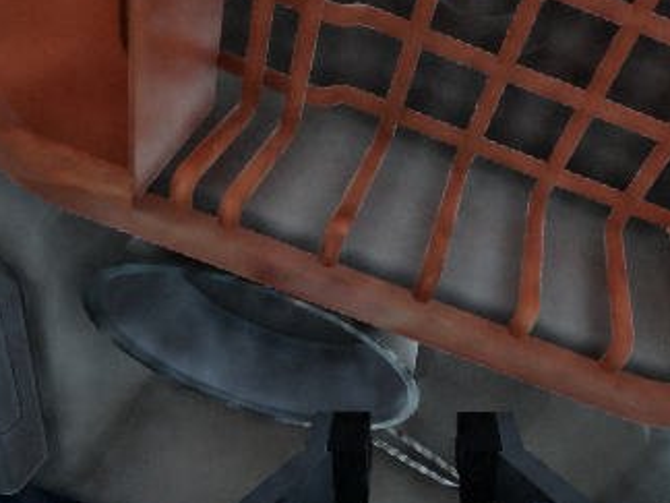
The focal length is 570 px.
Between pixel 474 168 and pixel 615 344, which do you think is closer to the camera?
pixel 615 344

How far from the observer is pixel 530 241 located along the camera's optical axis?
0.392 feet

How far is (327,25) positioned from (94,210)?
7.3 cm

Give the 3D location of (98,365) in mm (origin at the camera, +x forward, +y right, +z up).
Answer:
(191, -75, -37)

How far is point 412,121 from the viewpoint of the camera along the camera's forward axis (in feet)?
0.43

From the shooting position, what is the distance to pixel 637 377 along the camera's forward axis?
0.11m

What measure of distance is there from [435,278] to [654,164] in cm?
5.9

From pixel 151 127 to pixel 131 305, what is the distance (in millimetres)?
93

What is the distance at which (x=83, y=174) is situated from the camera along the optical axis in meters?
0.11

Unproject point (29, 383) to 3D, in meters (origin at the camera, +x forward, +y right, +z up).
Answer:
(0.169, -0.084, -0.037)

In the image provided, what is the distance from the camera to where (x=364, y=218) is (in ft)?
0.40

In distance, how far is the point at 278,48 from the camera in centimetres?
15.3

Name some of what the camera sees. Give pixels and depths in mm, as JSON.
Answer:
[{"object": "orange dish rack", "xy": [85, 98], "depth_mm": 127}]

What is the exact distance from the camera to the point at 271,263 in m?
0.11

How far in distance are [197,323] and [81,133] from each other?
0.10m

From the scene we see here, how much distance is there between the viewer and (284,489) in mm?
121

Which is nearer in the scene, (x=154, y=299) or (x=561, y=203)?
(x=561, y=203)
